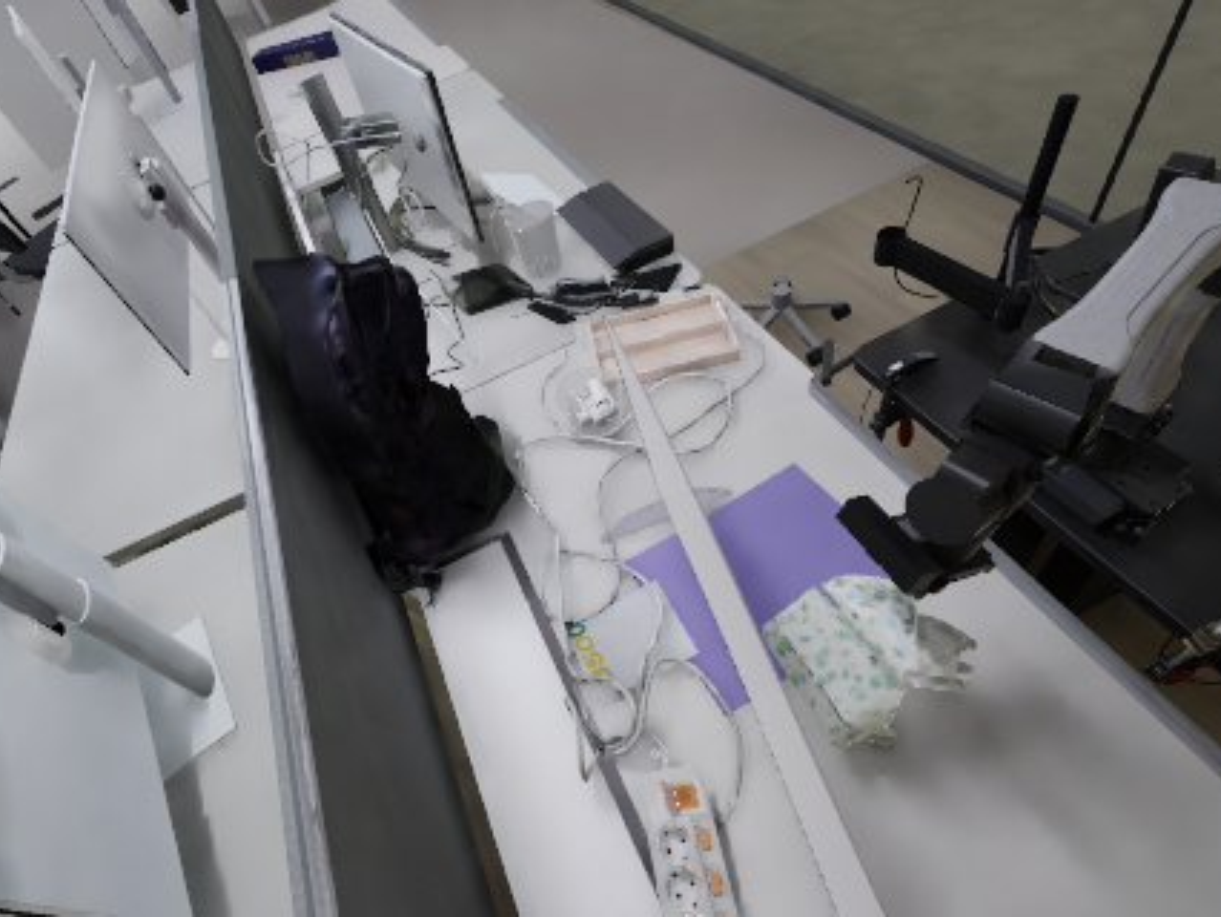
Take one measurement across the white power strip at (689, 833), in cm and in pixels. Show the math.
Actual span ~ 7.7 cm
Edge pixels: (647, 844), (716, 827)
Span in the image = sqrt((716 - 647)**2 + (844 - 827)**2) = 71 px
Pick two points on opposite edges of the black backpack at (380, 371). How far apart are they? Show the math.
Actual span ~ 45.4 cm
Edge pixels: (333, 261), (457, 547)
Span in the image = sqrt((457 - 333)**2 + (547 - 261)**2) = 312 px
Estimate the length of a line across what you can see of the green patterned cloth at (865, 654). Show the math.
Actual span ~ 15.7 cm
Edge pixels: (803, 699), (922, 614)
Span in the image = sqrt((922 - 803)**2 + (699 - 614)**2) = 146 px
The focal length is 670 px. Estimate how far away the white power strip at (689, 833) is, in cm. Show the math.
Distance = focal length * actual span / span in the image = 670 * 7.7 / 71 = 72.7 cm
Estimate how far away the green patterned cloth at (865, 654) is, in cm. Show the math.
Distance = focal length * actual span / span in the image = 670 * 15.7 / 146 = 72.0 cm
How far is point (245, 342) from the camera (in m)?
0.904
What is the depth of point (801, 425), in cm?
109.7
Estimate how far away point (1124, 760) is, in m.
0.720
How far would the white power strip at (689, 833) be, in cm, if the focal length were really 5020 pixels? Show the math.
Distance = focal length * actual span / span in the image = 5020 * 7.7 / 71 = 544.4 cm
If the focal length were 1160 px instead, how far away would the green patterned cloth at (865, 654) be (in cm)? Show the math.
Distance = focal length * actual span / span in the image = 1160 * 15.7 / 146 = 124.7 cm
